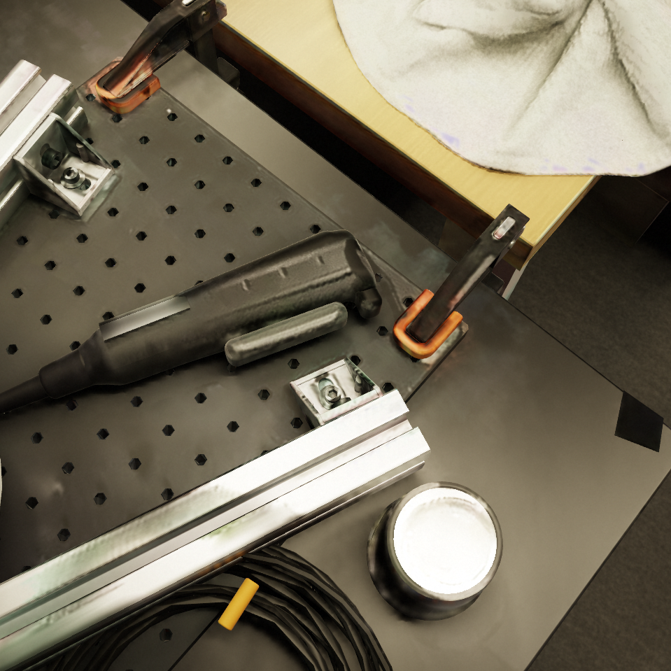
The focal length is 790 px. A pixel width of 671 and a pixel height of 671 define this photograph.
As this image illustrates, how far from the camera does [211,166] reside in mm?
514

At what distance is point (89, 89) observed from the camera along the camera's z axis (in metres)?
0.533

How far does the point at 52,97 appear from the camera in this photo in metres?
0.481

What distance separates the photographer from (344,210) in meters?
0.520

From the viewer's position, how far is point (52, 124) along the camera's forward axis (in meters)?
0.476

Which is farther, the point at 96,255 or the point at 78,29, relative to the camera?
the point at 78,29

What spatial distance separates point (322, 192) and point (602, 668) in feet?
2.926

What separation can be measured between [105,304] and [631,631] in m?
0.963

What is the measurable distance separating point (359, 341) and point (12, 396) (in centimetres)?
19.6

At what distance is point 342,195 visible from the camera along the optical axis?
0.524m

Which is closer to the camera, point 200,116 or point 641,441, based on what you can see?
point 641,441

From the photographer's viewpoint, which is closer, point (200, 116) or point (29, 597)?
point (29, 597)

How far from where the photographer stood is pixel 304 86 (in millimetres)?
566

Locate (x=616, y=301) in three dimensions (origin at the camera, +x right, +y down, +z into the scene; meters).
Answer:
(0.470, -0.056, 1.320)

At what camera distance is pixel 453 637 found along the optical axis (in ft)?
1.383

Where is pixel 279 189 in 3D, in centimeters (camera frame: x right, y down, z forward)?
(-3.6, -9.4, 50.9)

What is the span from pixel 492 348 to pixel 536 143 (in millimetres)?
150

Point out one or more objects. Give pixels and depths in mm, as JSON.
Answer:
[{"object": "steel cup", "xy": [447, 562], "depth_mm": 381}]
